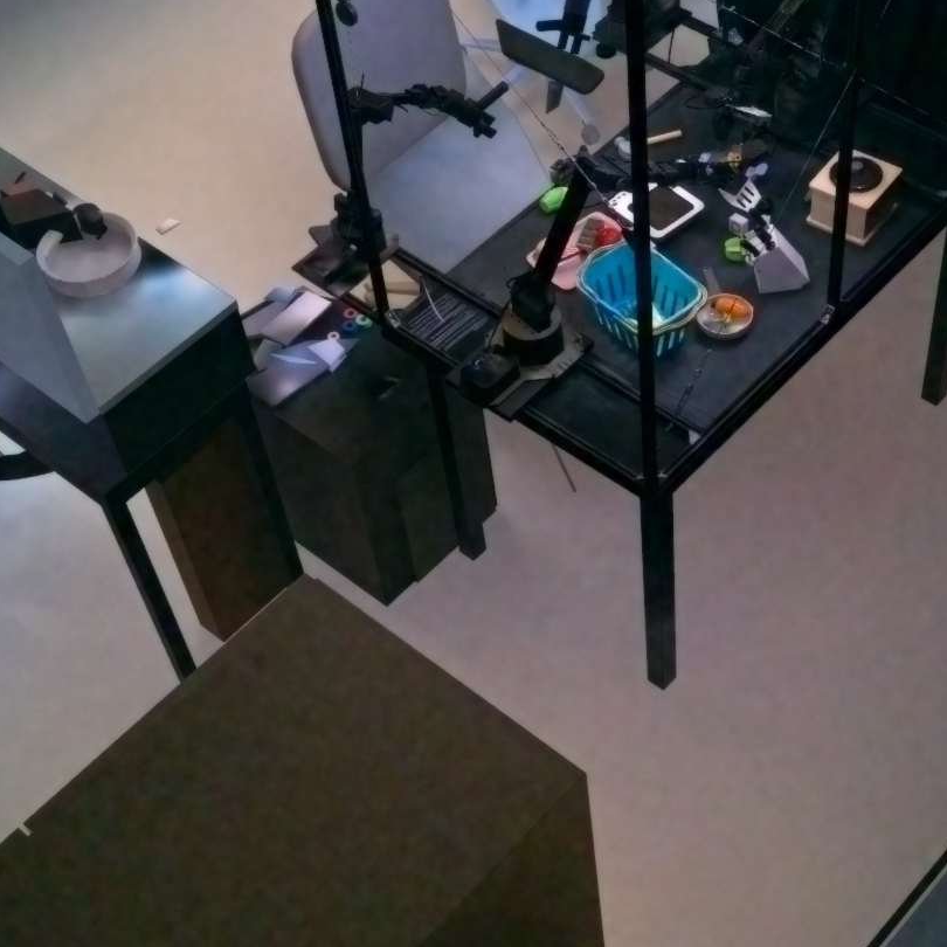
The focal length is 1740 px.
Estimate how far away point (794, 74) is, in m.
3.960
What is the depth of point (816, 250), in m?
3.828
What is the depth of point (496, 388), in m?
3.579
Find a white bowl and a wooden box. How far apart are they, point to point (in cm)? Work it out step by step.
White bowl: at (98, 260), depth ~ 368.9 cm
Wooden box: at (859, 209), depth ~ 375.9 cm
Difference in the image plane ~ 162.8 cm
Depth difference = 375.9 - 368.9 = 7.0 cm
Total distance = sqrt(difference in the image plane**2 + depth difference**2) = sqrt(162.8**2 + 7.0**2) = 163.0 cm
